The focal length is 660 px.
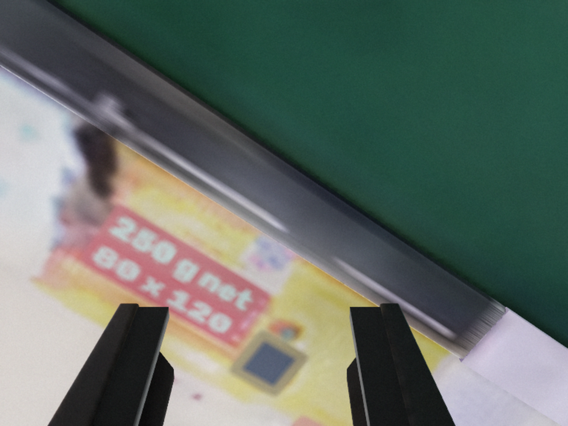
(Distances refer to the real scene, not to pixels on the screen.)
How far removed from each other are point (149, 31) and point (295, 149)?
0.053 metres

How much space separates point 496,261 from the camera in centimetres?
21.6

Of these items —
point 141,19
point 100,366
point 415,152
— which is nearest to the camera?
point 100,366

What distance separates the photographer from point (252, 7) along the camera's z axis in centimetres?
18.0

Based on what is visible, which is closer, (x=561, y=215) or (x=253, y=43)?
(x=253, y=43)

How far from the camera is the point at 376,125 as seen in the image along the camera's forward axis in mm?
195

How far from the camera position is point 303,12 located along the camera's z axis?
182mm

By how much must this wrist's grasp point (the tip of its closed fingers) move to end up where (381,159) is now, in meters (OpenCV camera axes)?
(0.036, -0.048, 0.031)

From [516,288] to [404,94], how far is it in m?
0.079

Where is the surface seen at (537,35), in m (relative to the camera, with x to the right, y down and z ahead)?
(0.073, -0.051, 0.189)

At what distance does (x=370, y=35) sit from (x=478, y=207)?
0.065 metres

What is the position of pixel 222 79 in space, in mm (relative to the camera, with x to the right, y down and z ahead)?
(-17, -38, 186)

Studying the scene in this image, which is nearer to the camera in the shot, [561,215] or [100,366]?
[100,366]

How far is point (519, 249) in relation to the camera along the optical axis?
0.215m

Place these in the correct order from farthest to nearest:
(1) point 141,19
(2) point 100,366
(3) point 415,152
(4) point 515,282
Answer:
(4) point 515,282 > (3) point 415,152 > (1) point 141,19 > (2) point 100,366

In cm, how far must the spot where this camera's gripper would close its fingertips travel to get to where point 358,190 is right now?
5.9

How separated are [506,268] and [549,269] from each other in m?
0.015

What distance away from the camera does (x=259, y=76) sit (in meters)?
0.187

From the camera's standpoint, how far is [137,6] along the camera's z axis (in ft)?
0.581

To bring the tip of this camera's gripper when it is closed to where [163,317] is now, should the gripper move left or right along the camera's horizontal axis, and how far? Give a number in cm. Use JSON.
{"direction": "left", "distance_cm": 2.3}

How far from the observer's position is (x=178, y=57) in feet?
0.601

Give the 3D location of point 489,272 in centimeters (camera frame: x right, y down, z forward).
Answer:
(6.8, 2.0, 21.7)

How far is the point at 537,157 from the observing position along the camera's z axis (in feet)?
0.668

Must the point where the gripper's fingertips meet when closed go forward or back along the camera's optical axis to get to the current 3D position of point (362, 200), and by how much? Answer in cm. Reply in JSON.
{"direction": "forward", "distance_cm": 3.5}

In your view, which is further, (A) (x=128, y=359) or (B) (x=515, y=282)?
(B) (x=515, y=282)

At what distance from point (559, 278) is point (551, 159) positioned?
4.3 centimetres

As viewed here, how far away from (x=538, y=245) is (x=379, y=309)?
82 mm
